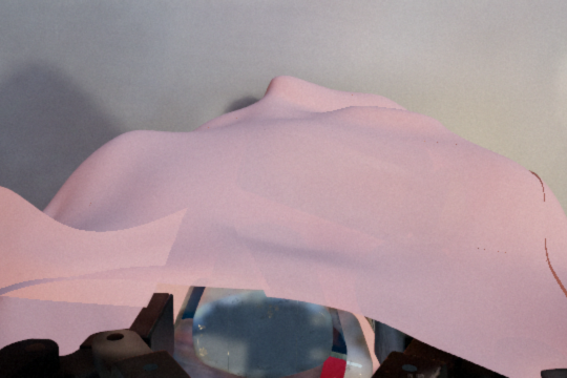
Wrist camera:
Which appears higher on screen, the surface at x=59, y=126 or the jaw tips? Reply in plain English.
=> In the picture, the surface at x=59, y=126 appears higher than the jaw tips.
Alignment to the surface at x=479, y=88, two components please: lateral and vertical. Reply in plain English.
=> 111 millimeters right and 86 millimeters up, then it's aligned.
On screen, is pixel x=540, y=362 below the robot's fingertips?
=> Yes.
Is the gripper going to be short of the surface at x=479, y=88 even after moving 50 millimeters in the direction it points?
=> Yes
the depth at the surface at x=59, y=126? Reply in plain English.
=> It's roughly 281 millimeters from the lens.
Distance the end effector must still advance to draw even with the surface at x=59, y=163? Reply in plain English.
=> 103 millimeters ahead.
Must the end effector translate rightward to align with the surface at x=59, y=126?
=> No
